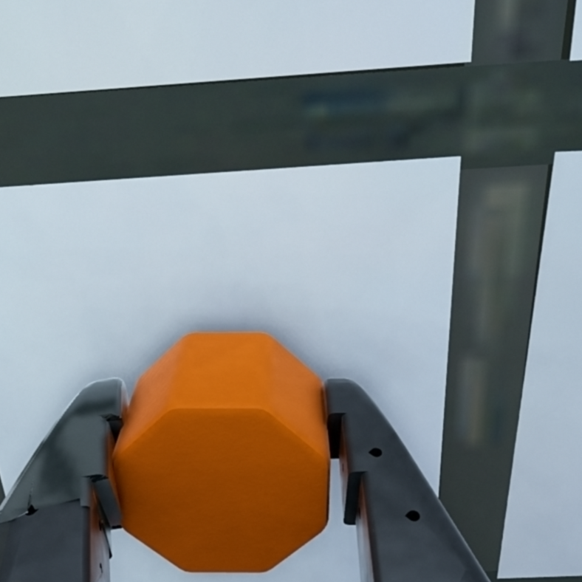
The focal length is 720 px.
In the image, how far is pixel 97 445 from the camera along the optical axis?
0.309 ft

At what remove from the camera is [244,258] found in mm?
121

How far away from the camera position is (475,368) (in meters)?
0.132

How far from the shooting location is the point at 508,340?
129mm

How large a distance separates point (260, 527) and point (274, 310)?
0.039 m

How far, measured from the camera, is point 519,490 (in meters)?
0.143

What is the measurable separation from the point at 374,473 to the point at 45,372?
0.068m

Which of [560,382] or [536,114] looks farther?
[560,382]

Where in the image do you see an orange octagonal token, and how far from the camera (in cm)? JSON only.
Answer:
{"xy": [185, 457], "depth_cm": 9.4}

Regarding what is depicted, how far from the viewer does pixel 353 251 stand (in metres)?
0.121

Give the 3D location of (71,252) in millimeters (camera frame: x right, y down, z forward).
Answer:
(-37, -6, 120)

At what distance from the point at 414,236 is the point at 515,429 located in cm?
4.5

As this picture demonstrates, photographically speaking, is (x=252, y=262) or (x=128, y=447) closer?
(x=128, y=447)

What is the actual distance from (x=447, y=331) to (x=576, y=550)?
0.060 metres

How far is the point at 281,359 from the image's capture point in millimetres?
106

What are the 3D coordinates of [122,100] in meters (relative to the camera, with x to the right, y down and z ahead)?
(-0.026, -0.029, 0.110)

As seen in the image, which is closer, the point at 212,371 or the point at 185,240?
the point at 212,371

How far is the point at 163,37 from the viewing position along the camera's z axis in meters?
0.106
